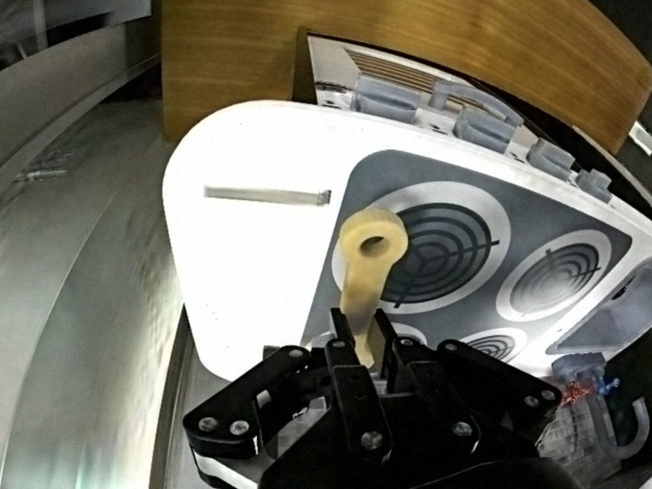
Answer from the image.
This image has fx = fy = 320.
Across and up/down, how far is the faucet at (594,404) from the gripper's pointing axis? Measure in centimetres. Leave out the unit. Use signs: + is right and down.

+37.7, +17.2

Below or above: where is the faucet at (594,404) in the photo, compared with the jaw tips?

below

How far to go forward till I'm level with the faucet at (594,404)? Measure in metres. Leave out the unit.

0.057

